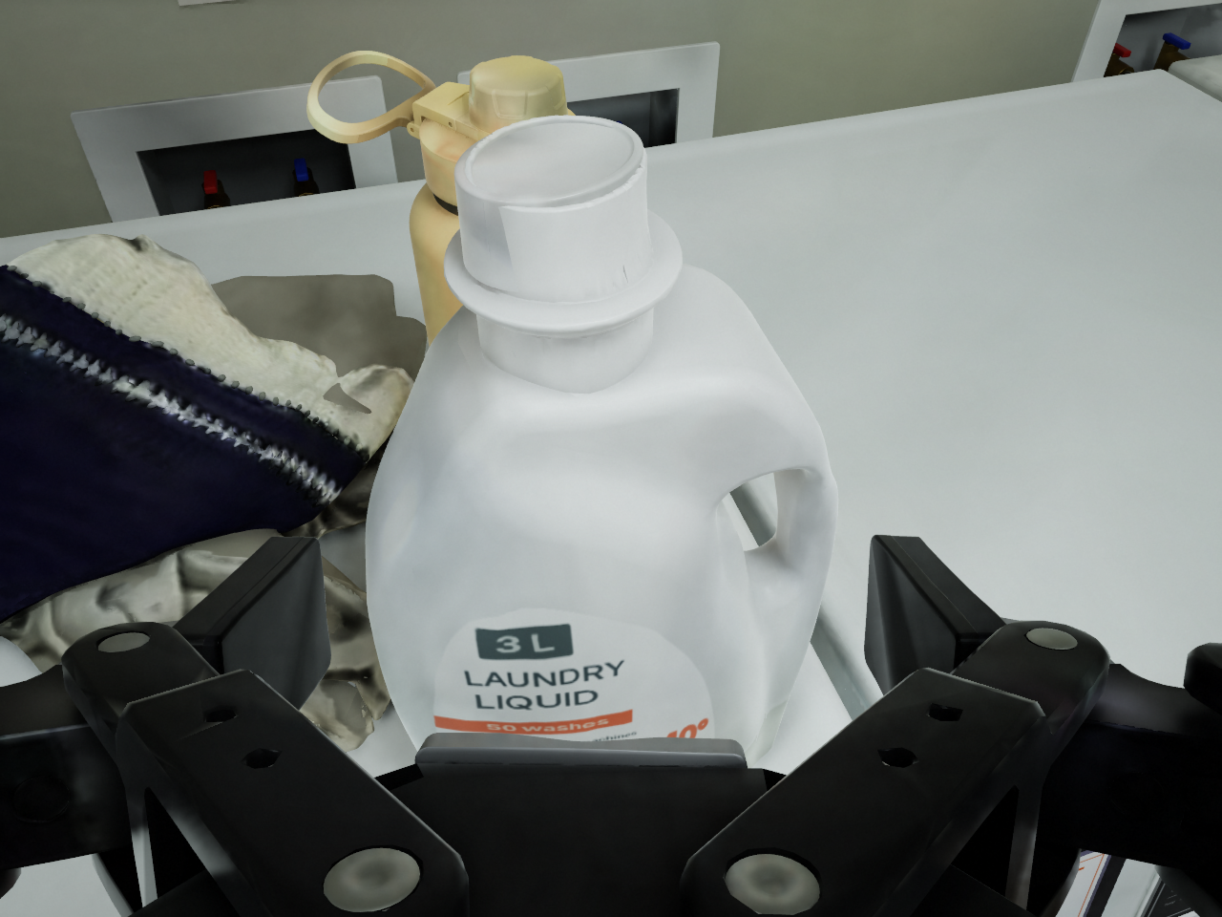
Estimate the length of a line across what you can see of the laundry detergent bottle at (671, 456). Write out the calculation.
Physical size: about 15.0 cm
Endpoints: (388, 442), (829, 464)
Apparent size = sqrt((829 - 388)^2 + (464 - 442)^2) = 442 px
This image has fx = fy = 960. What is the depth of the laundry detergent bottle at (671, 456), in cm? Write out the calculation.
Depth = focal length * physical size / apparent size = 960 * 15.0 / 442 = 32.6 cm
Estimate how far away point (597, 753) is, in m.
0.086
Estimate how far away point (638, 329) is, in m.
0.276
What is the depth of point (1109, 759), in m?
0.099
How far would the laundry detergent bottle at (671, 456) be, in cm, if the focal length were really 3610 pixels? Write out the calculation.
Depth = focal length * physical size / apparent size = 3610 * 15.0 / 442 = 122.5 cm
